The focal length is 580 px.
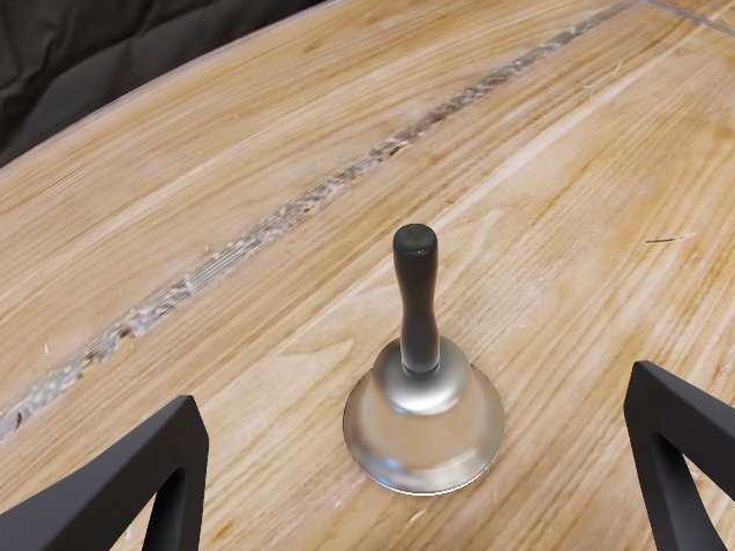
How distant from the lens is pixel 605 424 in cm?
25.7

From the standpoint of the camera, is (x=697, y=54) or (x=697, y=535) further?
(x=697, y=54)

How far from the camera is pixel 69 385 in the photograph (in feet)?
0.987

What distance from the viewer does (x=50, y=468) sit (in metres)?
0.267

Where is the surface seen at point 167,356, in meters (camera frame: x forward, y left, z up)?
(0.309, 0.112, -0.046)

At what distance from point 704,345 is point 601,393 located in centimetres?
7.0

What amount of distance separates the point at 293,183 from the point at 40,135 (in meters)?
0.282

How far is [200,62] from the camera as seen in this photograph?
53.3cm

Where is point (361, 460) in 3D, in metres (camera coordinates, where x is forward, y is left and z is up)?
(0.256, 0.004, -0.084)

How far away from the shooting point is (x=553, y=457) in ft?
0.823

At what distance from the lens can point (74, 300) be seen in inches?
13.49

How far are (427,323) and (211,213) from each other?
22.8 cm

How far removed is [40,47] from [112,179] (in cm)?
15.5

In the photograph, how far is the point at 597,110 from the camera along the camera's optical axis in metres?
0.427

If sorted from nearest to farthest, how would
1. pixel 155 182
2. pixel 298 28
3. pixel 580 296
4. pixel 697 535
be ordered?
pixel 697 535 → pixel 580 296 → pixel 155 182 → pixel 298 28

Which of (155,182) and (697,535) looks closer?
(697,535)

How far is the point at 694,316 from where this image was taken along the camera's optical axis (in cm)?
29.0
